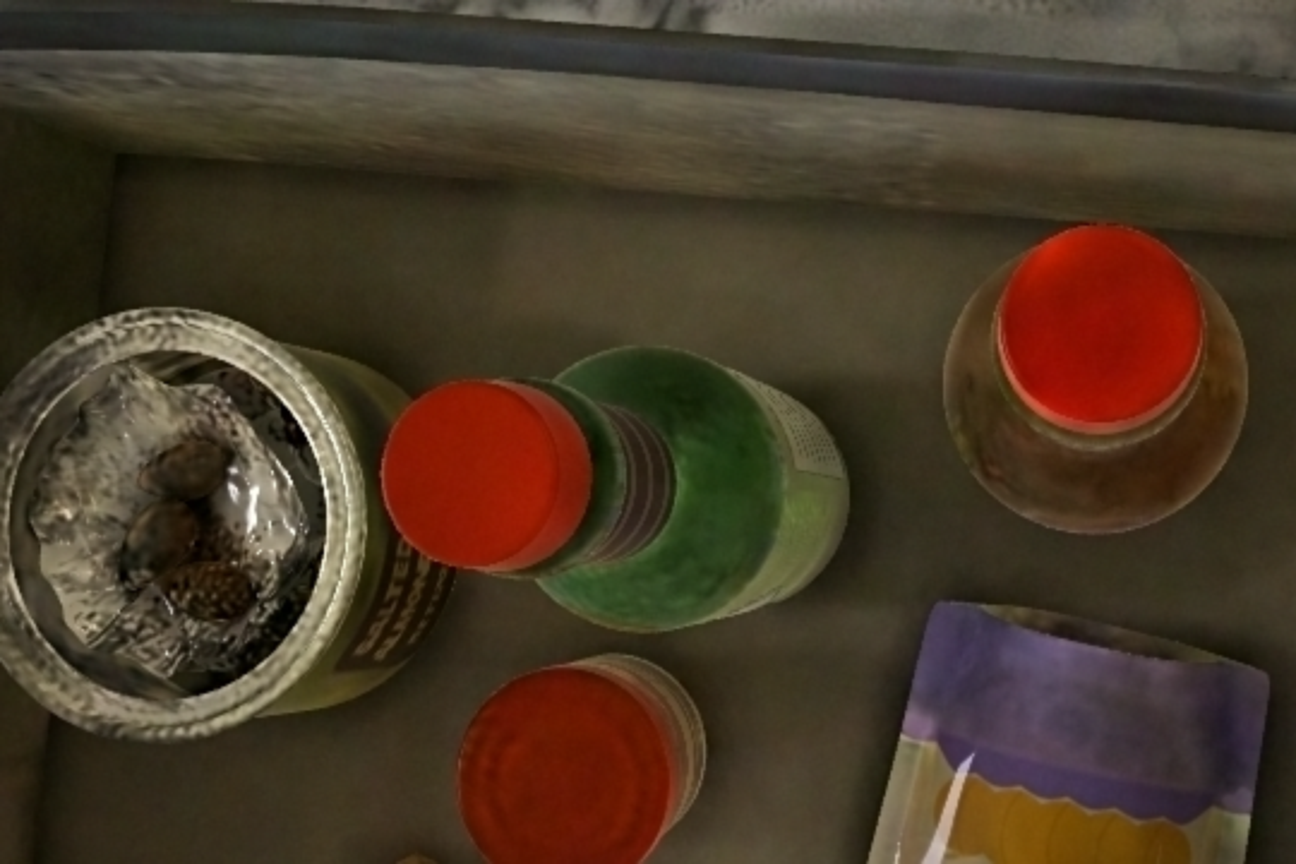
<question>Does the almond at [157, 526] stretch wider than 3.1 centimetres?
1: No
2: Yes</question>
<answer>1</answer>
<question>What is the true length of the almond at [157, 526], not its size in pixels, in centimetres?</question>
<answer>2.1 centimetres</answer>
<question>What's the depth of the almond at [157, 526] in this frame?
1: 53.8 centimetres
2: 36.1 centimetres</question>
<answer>2</answer>
